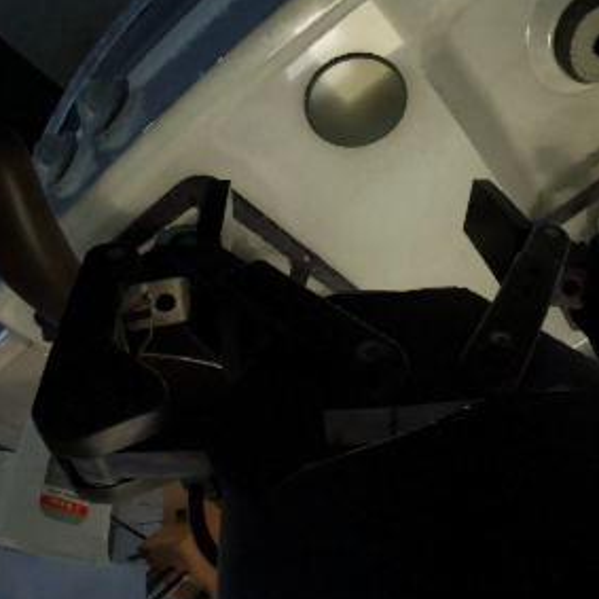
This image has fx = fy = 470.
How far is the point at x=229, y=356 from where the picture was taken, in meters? Roughly 0.112 metres from the viewpoint.
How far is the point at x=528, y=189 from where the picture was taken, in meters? Roughly 0.372 metres from the viewpoint.
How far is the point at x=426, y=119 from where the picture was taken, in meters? Roughly 0.287 metres from the viewpoint.
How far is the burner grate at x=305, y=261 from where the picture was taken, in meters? Roughly 0.372 metres from the viewpoint.
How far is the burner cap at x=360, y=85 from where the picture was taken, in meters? Roughly 0.259 metres from the viewpoint.
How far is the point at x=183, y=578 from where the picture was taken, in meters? Roughly 0.614 metres from the viewpoint.
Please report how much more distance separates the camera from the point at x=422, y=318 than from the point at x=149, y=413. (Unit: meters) About 0.024 metres further away.
